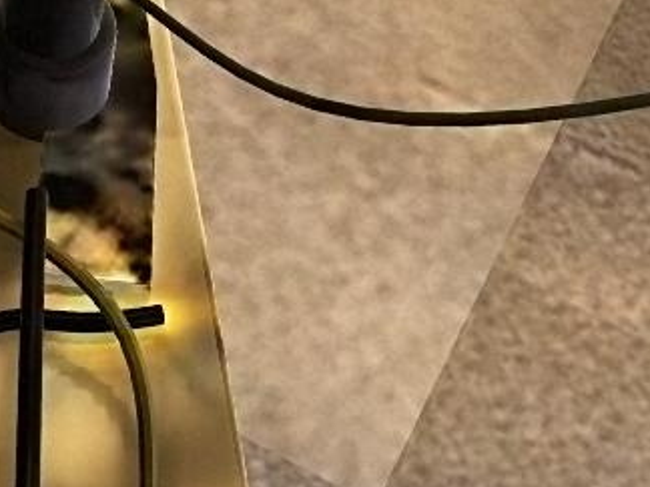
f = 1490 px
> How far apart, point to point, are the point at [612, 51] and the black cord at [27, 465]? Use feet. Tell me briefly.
I'd say 4.1 feet.
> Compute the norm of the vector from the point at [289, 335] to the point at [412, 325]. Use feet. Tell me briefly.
About 0.4 feet, straight-line.
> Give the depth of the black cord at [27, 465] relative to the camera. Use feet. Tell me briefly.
1.2 feet.
